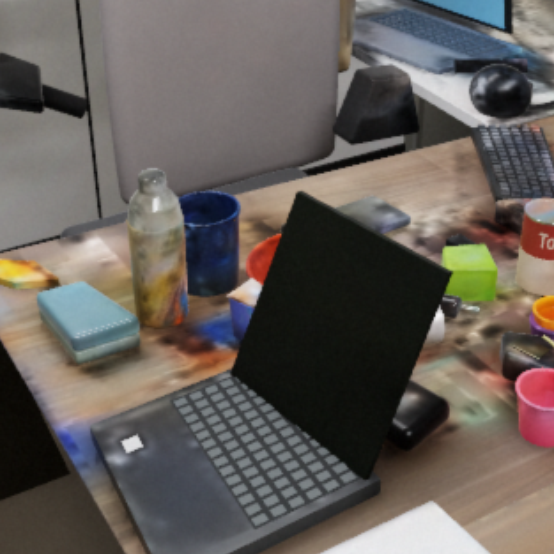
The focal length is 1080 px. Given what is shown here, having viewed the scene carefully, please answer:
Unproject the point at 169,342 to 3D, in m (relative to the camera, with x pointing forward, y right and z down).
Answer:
(1.229, -0.121, 0.074)

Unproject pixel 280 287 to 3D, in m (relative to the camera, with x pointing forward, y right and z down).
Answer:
(1.107, 0.004, 0.011)

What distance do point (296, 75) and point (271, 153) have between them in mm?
157

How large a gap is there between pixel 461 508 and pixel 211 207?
0.515m

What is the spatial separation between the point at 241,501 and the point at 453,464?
8.53 inches

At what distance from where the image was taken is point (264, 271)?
128.3 centimetres

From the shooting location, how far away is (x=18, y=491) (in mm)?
2085

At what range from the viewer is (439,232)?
56.50 inches

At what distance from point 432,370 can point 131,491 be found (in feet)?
1.197

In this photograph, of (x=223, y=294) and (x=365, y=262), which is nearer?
(x=365, y=262)

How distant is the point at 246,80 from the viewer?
1.970 meters

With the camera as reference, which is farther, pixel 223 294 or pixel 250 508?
pixel 223 294

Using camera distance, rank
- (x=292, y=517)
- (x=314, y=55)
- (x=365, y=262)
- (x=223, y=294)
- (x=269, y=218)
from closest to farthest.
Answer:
(x=292, y=517)
(x=365, y=262)
(x=223, y=294)
(x=269, y=218)
(x=314, y=55)

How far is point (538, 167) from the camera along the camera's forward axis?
1556 mm

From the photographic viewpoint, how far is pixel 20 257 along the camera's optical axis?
1.390m

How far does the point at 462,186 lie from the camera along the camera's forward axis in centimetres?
154.8

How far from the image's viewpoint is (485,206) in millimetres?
1497
